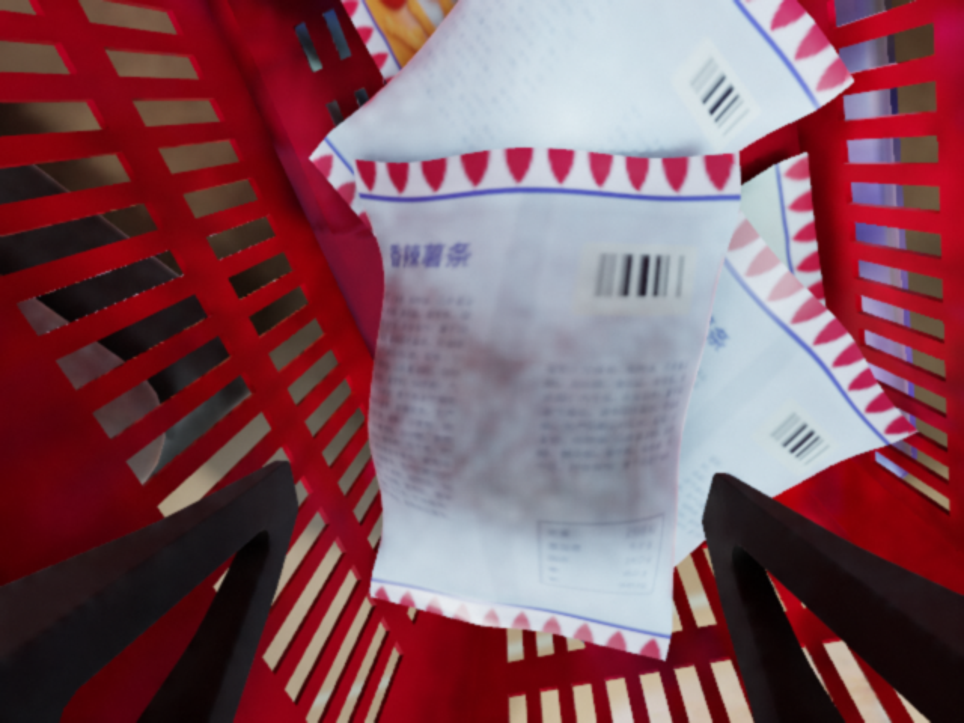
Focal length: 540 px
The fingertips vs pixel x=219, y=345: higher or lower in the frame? Lower
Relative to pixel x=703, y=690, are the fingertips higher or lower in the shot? Higher
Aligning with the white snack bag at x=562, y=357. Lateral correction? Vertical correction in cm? Right: 1.5 centimeters and up: 1.7 centimeters
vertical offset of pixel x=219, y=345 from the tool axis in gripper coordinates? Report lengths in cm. Down: 4.4 centimeters
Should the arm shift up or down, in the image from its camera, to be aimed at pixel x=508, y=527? Down
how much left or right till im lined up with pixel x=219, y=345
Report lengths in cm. Left: 14.5 centimeters
